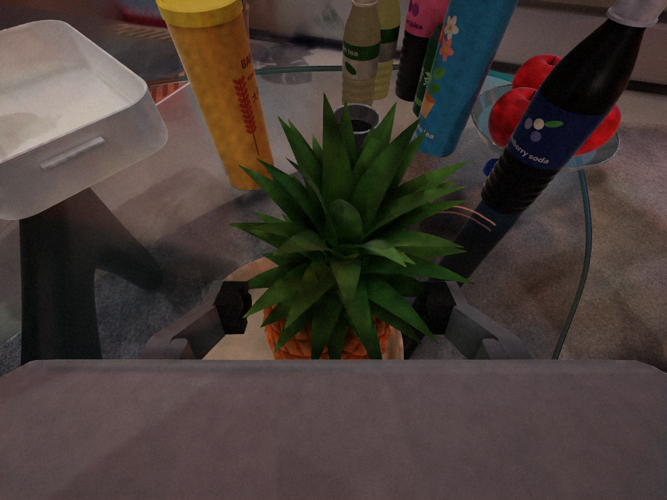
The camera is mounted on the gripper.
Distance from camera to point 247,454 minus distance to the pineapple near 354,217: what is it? -37mm
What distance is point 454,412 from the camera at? 75mm
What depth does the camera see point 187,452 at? 68mm
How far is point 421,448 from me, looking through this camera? 69mm
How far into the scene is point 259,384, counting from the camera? 81mm
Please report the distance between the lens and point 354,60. 407mm
